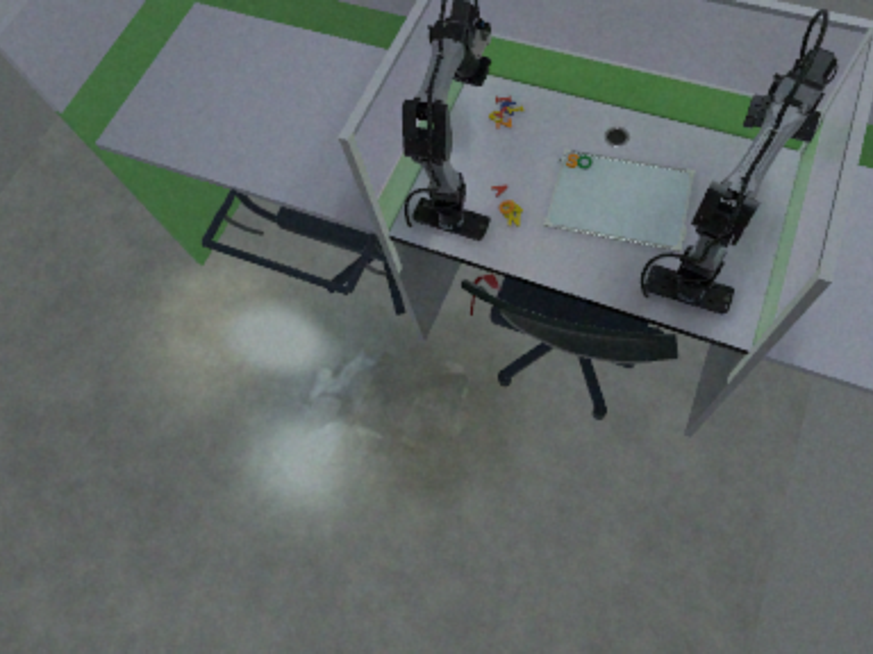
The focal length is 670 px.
What is the longest dimension of the whiteboard? (in meters)
Answer: 0.3 m end to end.
depth from camera for the whiteboard
(in meters)
Answer: It's about 1.7 m away.
distance from the chair located at x=610, y=334 to the whiteboard located at x=626, y=207? (in meters)
Answer: My estimate is 0.4 m.
Please tell me the depth of the chair located at x=610, y=334 as seen from the camera. (in meters)
Answer: About 1.6 m from the camera.
